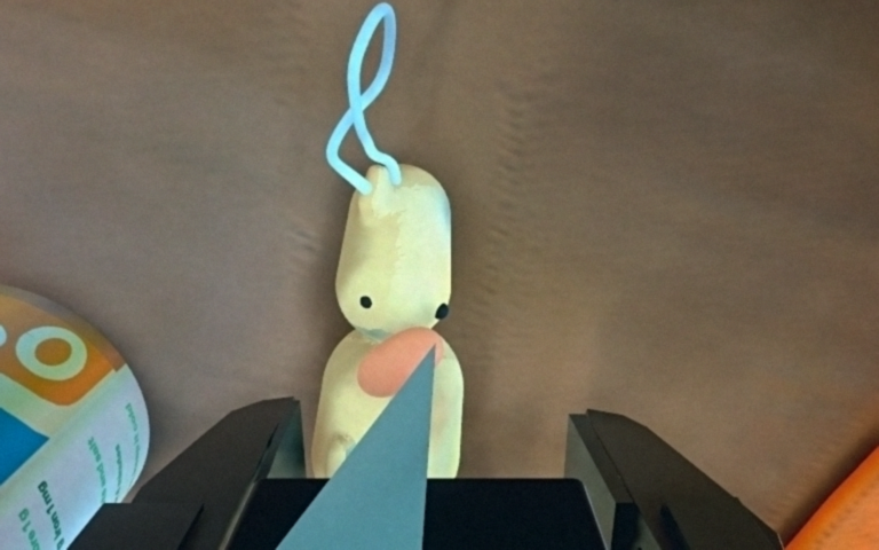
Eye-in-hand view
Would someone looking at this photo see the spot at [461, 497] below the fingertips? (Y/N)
Y.
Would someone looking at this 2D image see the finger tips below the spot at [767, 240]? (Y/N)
Y.
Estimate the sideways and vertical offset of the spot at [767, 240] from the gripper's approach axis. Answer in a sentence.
Move the gripper 6.9 cm to the right and 3.7 cm up.
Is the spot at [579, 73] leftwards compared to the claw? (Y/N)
N
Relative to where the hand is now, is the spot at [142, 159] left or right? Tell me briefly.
Left, judging by the image.
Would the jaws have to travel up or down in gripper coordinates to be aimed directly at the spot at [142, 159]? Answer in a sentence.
To aim directly at the spot at [142, 159], the end effector must shift, in its own frame, up.
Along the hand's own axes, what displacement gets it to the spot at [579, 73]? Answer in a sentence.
The TCP reaches the spot at [579, 73] after a tool-frame translation of 2.8 cm to the right, 6.9 cm up and 1.6 cm forward.
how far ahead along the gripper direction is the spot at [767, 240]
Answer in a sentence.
That'd be 1.6 cm.
